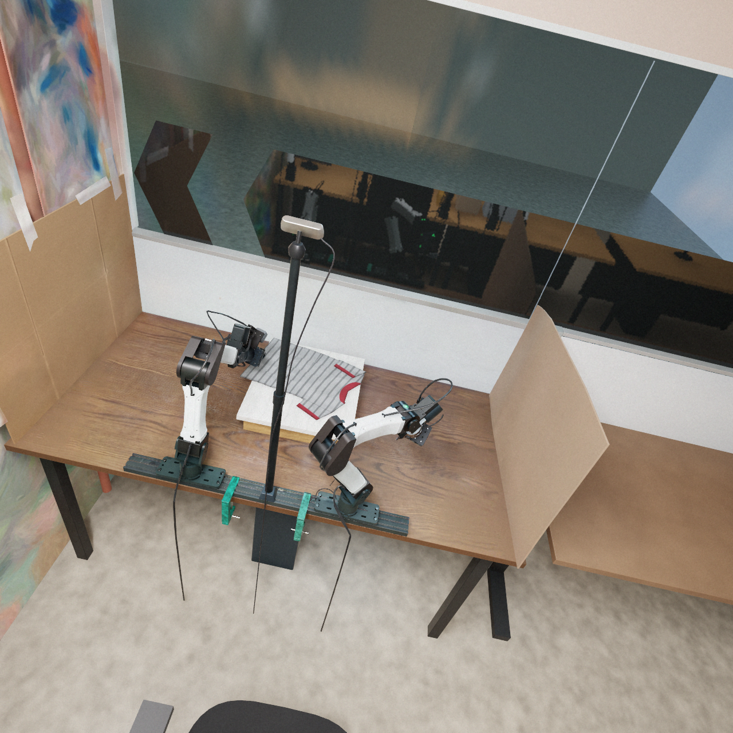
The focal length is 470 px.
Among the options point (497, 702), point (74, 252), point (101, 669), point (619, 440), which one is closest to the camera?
point (74, 252)

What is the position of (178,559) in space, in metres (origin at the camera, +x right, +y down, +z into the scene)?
(-0.663, 0.683, 1.657)

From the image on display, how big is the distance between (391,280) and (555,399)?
2.552 ft

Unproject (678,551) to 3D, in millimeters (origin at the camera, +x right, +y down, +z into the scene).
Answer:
(1096, 648, 1645)

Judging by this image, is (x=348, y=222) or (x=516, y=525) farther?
(x=348, y=222)

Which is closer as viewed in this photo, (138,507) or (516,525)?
(516,525)

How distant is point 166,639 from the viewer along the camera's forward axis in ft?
5.851

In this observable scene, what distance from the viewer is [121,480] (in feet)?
7.382

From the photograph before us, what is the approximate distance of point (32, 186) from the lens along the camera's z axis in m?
1.303

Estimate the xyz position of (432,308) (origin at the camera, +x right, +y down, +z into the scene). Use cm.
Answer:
(26.6, -23.1, 188.6)

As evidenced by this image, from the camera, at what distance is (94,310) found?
1719 millimetres

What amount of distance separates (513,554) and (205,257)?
5.150 ft

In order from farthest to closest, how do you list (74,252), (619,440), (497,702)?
(619,440), (497,702), (74,252)

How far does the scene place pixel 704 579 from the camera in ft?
5.169

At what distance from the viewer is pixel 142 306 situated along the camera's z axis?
2065 mm

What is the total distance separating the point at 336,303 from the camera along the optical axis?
192.7cm

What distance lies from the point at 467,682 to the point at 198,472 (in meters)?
1.378

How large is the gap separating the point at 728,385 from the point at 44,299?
254.3 centimetres

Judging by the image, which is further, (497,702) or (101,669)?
(497,702)

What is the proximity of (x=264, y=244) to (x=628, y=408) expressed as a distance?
170.4cm

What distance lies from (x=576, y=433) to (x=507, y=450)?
1.546 feet

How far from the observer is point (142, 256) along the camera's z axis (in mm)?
1908

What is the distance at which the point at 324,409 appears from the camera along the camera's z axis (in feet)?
5.597
